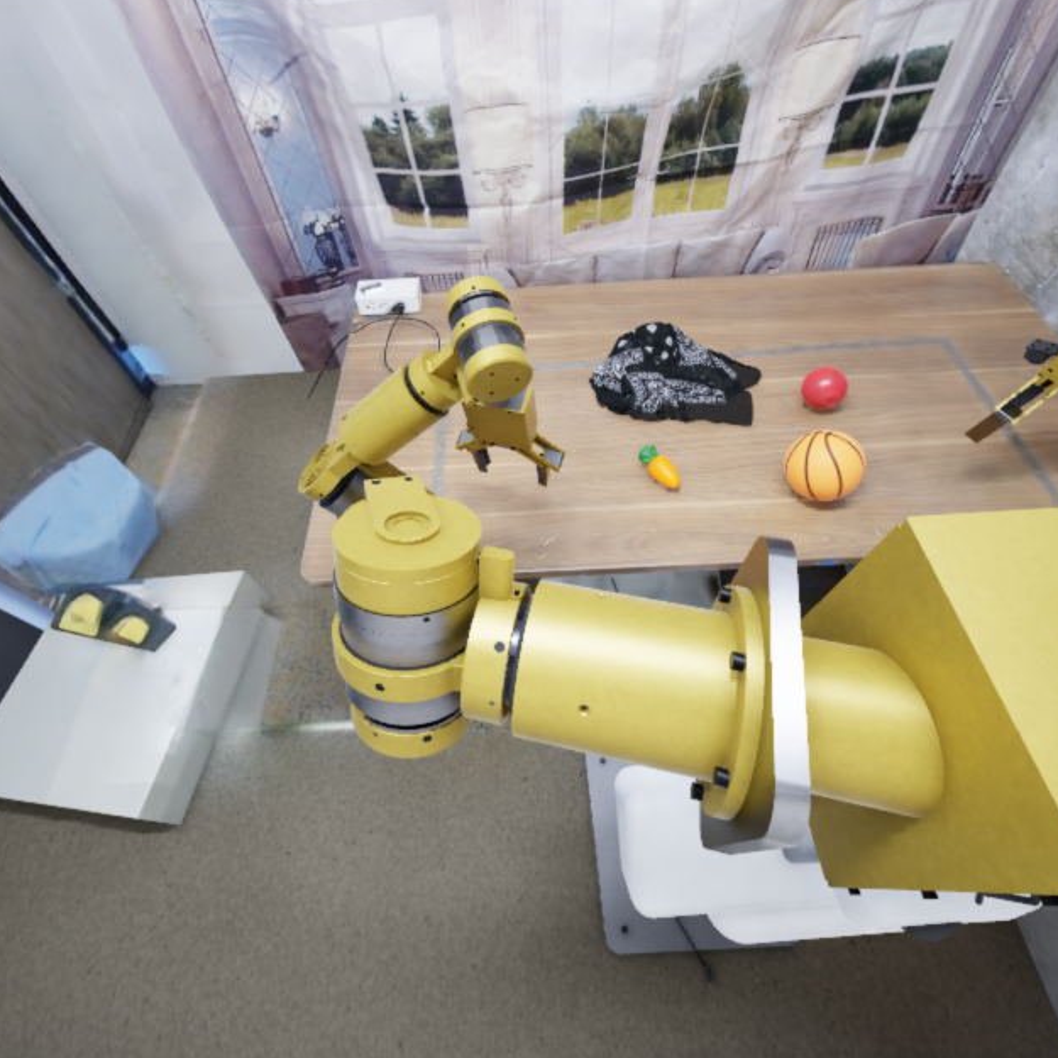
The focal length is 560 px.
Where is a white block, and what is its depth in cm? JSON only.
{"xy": [137, 754], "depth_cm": 139.8}
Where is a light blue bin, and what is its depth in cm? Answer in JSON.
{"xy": [70, 512], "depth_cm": 166.9}
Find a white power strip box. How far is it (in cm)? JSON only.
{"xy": [398, 295], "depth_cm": 124.2}
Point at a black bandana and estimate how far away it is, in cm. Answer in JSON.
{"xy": [627, 380], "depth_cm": 104.8}
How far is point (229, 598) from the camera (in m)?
1.629
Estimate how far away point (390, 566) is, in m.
0.317
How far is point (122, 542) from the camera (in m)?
1.797
